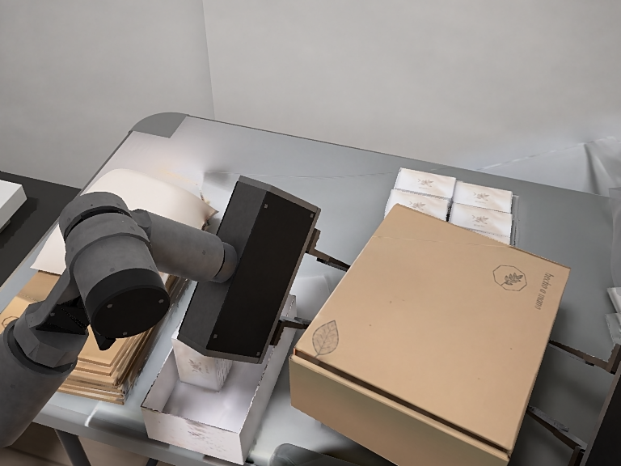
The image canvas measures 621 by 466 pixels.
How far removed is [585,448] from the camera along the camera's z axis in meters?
0.59

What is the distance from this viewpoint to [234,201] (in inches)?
24.36

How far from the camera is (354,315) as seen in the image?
0.66 m

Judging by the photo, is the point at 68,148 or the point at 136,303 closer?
the point at 136,303

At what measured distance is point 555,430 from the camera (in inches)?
24.66

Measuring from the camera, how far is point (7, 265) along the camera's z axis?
135.3 cm

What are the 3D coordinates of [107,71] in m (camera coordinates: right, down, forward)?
(-0.384, -0.305, 1.287)

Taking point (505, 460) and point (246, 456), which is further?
point (246, 456)

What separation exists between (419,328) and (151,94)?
834 millimetres

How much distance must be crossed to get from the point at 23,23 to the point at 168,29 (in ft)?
1.00

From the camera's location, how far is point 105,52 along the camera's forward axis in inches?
49.51

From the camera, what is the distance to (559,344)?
2.182 feet

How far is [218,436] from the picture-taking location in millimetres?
734

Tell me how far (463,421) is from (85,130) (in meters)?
1.09

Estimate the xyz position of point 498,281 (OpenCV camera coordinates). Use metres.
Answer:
(0.196, 0.051, 0.710)

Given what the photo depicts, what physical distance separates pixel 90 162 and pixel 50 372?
1039mm
